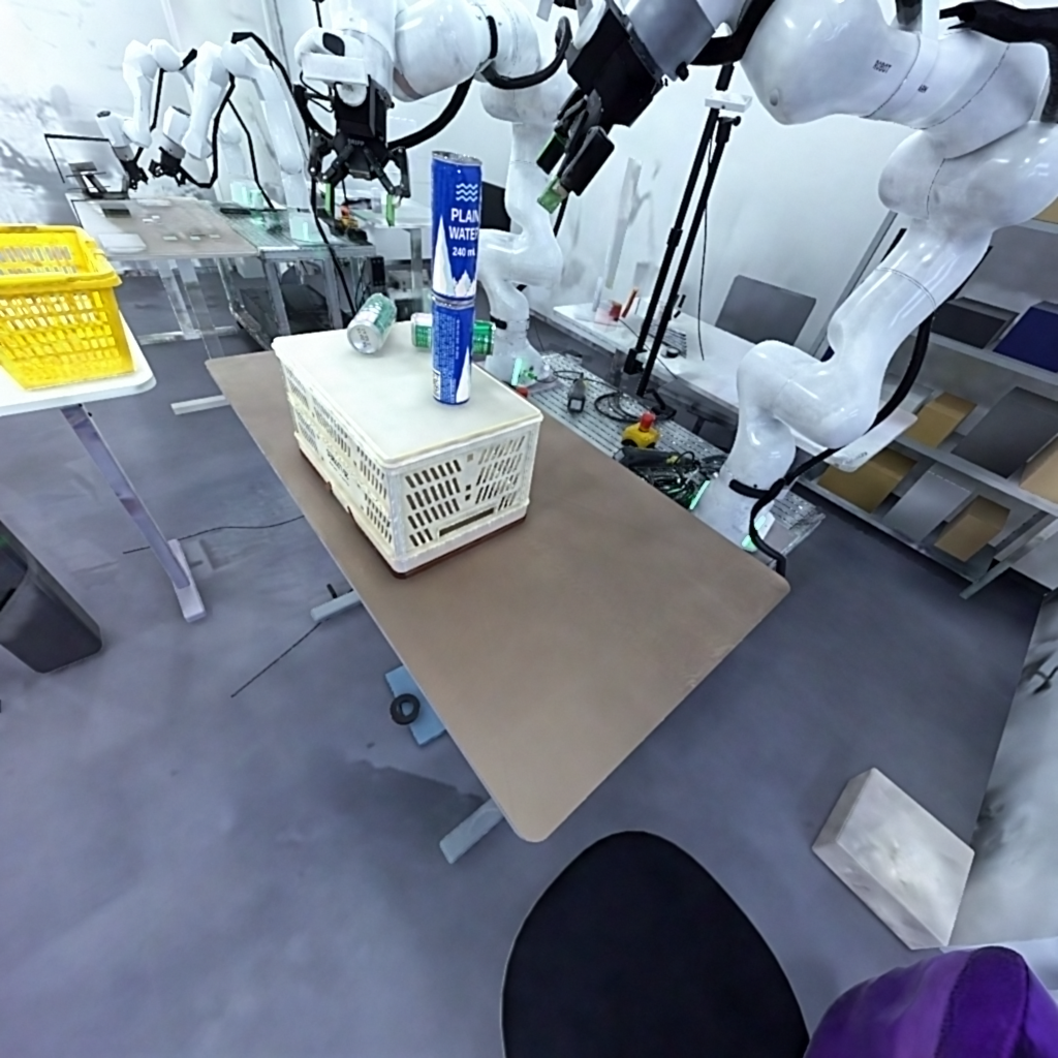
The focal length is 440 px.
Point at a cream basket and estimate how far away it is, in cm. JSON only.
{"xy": [405, 414], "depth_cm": 57.8}
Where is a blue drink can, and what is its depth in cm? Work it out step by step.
Location: (456, 236)
Edge pixels: (431, 227), (479, 227)
Size in the image = 479 - 431 = 48 px
True size ≈ 5.1 cm
Depth = focal length × true size / size in the image = 440 × 5.1 / 48 = 46.8 cm
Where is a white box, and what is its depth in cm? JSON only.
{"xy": [894, 875], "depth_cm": 112.2}
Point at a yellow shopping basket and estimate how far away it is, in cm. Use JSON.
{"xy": [91, 349], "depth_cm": 84.2}
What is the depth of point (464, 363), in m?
0.570
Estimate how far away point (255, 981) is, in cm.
92.7
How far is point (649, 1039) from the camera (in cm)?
63.3
